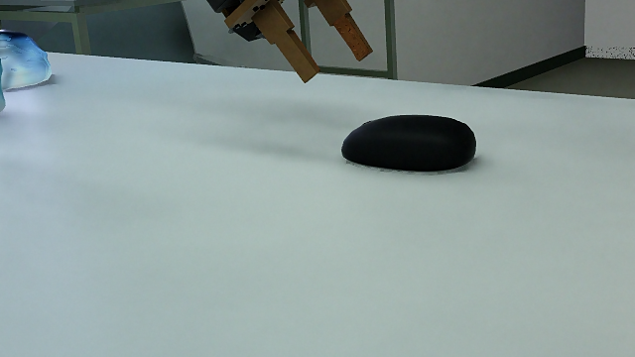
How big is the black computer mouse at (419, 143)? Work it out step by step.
Real size ≈ 9.6 cm
Endpoints: (343, 143), (476, 143)
Size in pixels = 476 - 343 = 133 px
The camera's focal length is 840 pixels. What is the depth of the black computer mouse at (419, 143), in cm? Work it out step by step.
Depth = focal length · real size / size in pixels = 840 · 9.6 / 133 = 60.6 cm
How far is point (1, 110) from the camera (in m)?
0.866
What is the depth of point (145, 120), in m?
0.801
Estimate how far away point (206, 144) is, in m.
0.696
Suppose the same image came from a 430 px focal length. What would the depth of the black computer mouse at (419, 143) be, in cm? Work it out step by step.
Depth = focal length · real size / size in pixels = 430 · 9.6 / 133 = 31.0 cm
